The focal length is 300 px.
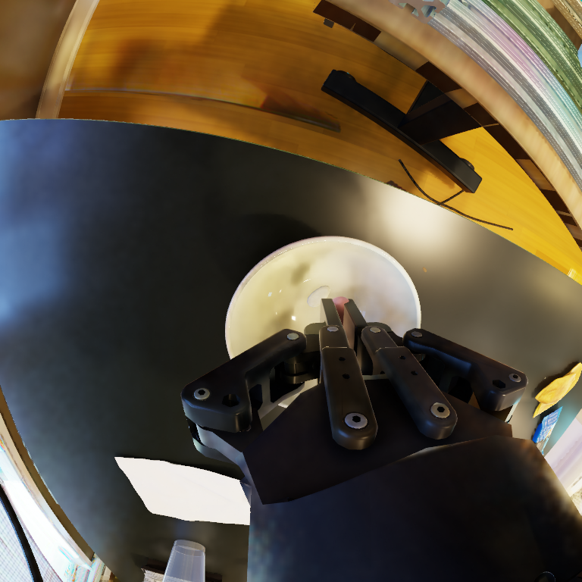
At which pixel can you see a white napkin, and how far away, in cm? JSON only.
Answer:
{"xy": [227, 501], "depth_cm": 32.7}

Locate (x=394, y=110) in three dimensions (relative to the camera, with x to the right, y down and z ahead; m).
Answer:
(0.297, -0.519, 0.704)

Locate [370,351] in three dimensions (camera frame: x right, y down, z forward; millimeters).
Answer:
(32, 24, 114)

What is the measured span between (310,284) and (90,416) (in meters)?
0.293

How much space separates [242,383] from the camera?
0.090 m

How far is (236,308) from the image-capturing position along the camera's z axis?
0.160 meters

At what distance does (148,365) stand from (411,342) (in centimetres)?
22.5

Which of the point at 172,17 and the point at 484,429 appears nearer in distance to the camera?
the point at 484,429

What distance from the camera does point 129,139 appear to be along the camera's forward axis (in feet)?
0.572

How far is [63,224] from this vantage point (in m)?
0.192

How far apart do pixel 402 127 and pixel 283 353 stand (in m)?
0.827

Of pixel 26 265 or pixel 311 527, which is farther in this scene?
pixel 26 265

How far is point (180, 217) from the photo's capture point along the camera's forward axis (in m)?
0.199

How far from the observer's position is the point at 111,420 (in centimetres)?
26.8

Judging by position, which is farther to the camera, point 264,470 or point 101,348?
point 101,348

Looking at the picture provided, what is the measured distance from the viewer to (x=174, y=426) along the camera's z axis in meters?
0.271

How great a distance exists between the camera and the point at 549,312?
24.8 cm

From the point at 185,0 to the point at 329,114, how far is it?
2.248 ft

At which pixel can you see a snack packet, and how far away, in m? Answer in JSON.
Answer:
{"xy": [541, 432], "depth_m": 0.316}
